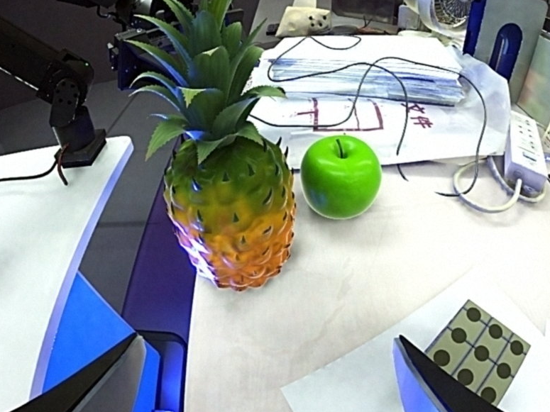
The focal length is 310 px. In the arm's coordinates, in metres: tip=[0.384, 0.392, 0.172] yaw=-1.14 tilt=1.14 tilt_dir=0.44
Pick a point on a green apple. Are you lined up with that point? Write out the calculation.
Green apple: at (330, 175)
Going straight down, the gripper lands at: (281, 406)
Offset right in the image ~ 0.044 m
Offset up in the image ~ 0.170 m
Image right, in the arm's axes = (cos(yaw), sin(yaw)) = (cos(-1.14), sin(-1.14)) = (0.418, -0.909)
Image up, in the arm's axes = (-sin(yaw), cos(yaw)) = (0.909, 0.418)
Move = offset right * image right + offset up * image up = 0.044 * (0.418, -0.909) + 0.170 * (0.909, 0.418) = (0.173, 0.031) m
New position = tip + move = (0.384, 0.392) + (0.173, 0.031) = (0.557, 0.423) m
Distance to move = sqrt(0.173**2 + 0.031**2) = 0.176 m
Lined up (within 0.02 m)? 0.176 >= 0.02, so no
